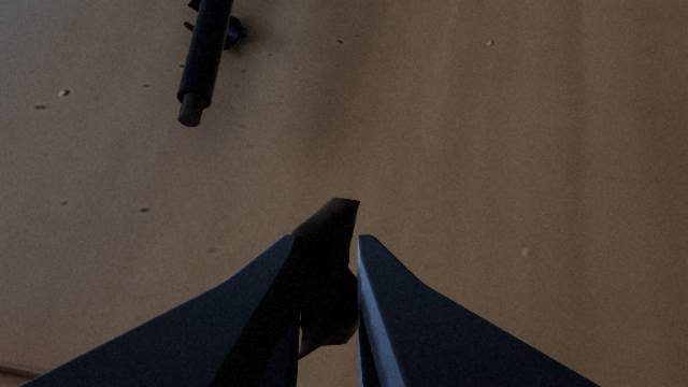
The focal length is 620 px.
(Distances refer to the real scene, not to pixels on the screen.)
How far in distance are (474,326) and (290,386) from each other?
4.7cm

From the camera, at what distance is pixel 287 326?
108 millimetres

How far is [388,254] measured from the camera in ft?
0.328

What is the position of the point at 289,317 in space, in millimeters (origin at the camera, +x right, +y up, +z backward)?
(-9, -22, -108)

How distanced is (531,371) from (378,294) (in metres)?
0.026

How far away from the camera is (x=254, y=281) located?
85 mm

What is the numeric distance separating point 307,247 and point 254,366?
1.82 inches

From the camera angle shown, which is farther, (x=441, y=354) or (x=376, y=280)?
(x=376, y=280)

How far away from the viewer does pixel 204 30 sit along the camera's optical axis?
0.282 m

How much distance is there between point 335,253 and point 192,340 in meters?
0.057

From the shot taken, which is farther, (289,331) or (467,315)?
(289,331)

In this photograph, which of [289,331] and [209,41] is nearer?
[289,331]

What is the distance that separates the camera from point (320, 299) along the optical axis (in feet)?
0.383

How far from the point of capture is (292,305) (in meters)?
0.104

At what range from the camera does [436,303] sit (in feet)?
0.246

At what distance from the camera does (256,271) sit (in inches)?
3.52

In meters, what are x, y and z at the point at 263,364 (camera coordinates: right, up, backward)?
(-0.010, -0.021, -0.077)
